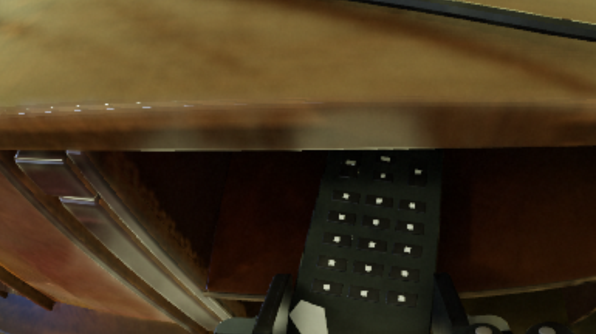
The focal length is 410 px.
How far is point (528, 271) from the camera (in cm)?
16.8
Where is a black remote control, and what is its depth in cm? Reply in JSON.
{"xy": [367, 194], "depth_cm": 16.6}
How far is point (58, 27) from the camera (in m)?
0.095
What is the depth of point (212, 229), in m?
0.181
